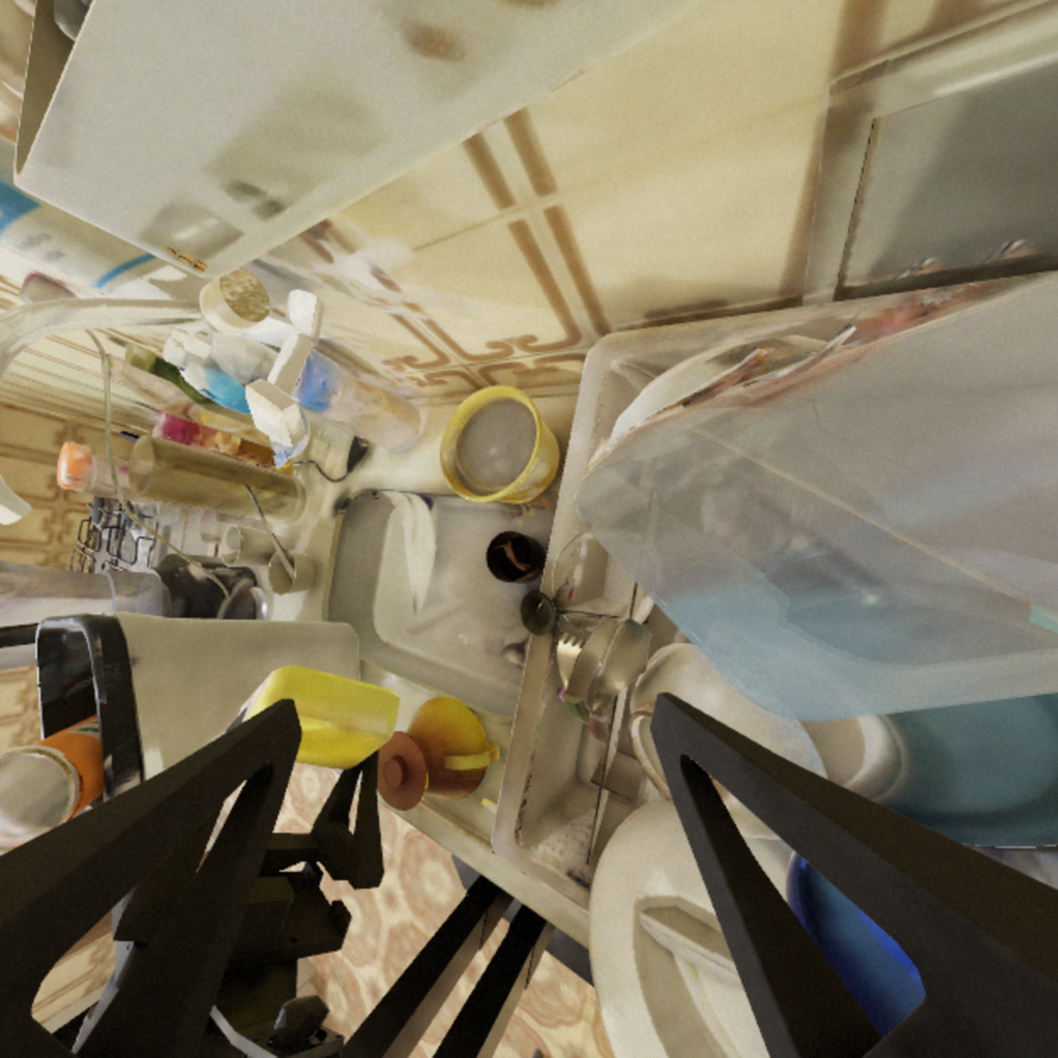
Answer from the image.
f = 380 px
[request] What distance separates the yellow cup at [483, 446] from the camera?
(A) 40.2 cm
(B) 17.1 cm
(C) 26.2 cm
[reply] A
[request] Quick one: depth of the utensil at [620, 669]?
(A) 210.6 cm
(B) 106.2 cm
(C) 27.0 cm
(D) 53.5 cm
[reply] C
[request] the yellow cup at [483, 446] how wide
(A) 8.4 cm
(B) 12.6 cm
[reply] B
